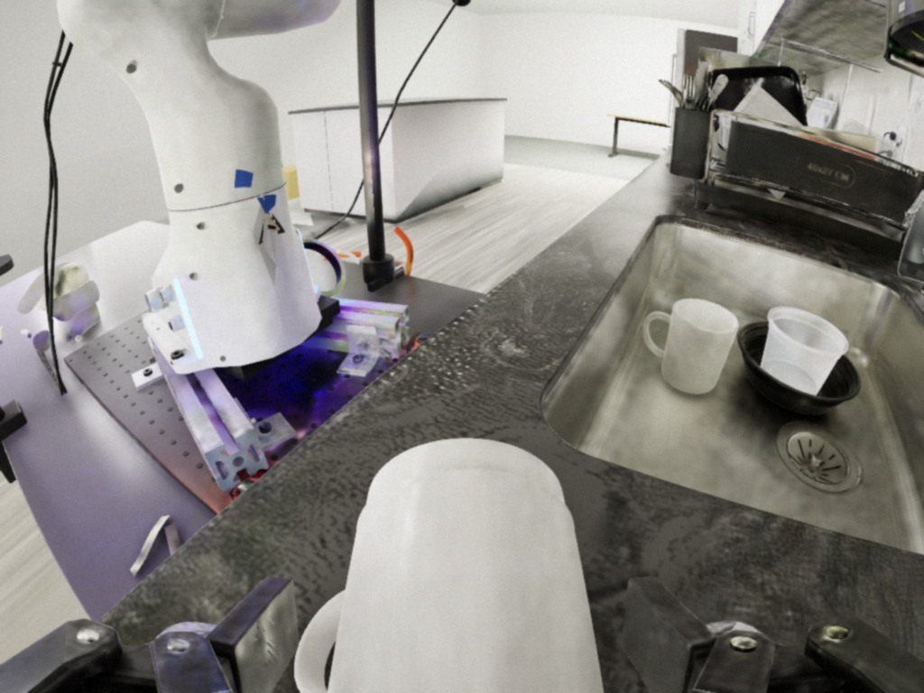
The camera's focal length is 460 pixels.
Query: Looking at the image, is the white mug @ [706, 342] situated on the gripper's left or right?
Result: Right.
Query: How far from the tips of my gripper is the spot at pixel [605, 510]? [millimetres]
Result: ~96 millimetres.
Query: Check the distance from my fingertips to the spot at pixel [187, 33]. [millimetres]
Result: ~370 millimetres.
Query: Left or right of the gripper: the spot at pixel [123, 416]?
Result: Left.
